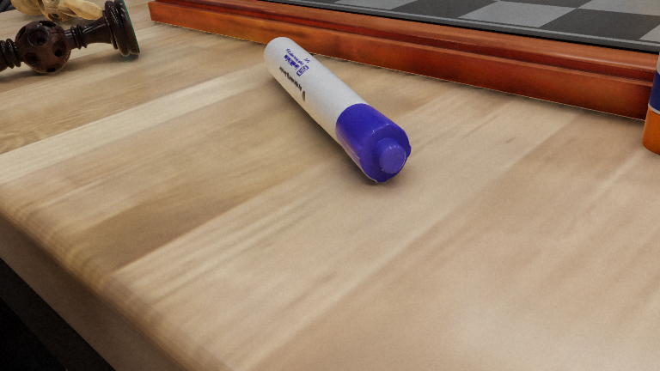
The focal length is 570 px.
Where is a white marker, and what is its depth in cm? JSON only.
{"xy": [305, 85], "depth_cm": 21.2}
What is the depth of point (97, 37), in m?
0.307
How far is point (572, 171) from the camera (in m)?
0.173
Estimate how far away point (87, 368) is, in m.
0.246
